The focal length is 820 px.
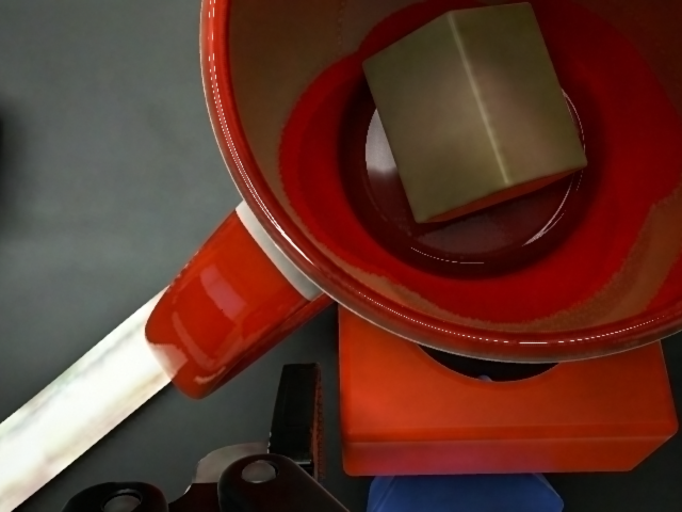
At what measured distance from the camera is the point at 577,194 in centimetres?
20.8

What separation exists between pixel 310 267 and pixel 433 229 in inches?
4.14

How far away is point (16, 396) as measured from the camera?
22.7 cm

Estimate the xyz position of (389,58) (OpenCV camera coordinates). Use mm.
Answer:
(11, -45, 184)

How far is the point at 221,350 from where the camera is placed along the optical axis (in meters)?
0.132

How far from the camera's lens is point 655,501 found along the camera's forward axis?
0.214m

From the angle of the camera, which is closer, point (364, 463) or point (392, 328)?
point (392, 328)

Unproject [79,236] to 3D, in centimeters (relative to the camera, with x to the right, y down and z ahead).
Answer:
(-7.3, -0.6, 22.8)

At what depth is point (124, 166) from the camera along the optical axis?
228 mm

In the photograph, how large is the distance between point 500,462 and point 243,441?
0.084 meters

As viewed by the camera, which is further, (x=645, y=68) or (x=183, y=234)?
(x=183, y=234)

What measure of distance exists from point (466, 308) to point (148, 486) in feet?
0.175

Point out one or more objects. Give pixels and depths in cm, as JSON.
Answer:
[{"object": "beige block", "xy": [481, 122], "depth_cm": 17.3}, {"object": "orange arch block", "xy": [445, 435], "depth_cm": 14.7}]

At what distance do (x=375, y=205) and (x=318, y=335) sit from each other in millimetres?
39

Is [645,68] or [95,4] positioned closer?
[645,68]

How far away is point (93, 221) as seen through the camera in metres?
0.228

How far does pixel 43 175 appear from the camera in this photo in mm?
229

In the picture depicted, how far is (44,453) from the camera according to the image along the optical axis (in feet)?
0.717
